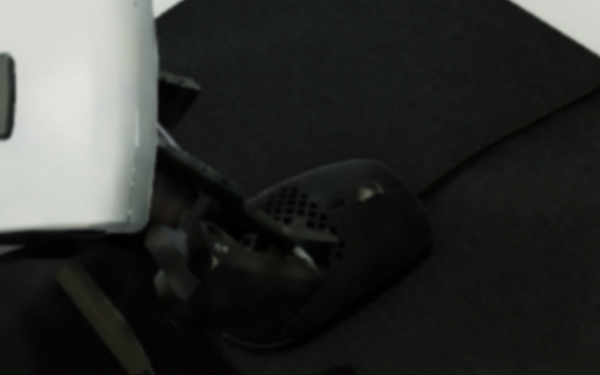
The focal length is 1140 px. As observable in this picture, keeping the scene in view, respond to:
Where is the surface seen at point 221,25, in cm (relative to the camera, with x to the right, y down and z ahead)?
(-4.4, -9.0, 62.7)

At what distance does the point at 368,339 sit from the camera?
1.696ft

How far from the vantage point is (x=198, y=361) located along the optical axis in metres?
0.505

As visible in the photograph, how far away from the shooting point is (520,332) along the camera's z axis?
0.524 m

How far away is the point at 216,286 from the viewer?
34.9 cm

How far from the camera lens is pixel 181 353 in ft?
1.664

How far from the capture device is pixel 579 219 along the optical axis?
56.2 cm

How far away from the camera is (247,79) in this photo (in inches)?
23.80

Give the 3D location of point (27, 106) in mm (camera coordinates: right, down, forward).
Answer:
(-64, -19, 264)

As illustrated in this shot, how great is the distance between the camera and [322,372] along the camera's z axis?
506 mm

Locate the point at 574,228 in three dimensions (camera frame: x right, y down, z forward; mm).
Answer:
(129, 19, 559)

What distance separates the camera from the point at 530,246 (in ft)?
1.809
